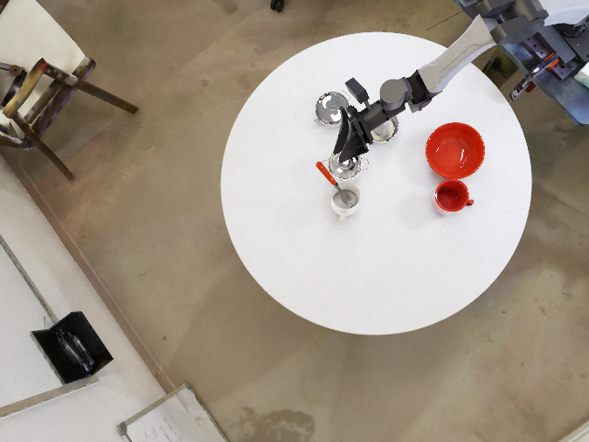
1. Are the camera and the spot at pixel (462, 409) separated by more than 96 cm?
yes
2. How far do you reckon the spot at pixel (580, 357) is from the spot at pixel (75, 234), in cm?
234 cm
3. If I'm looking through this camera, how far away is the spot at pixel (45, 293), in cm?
169 cm
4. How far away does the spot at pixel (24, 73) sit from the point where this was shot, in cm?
196 cm
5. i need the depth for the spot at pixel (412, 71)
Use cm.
146 cm
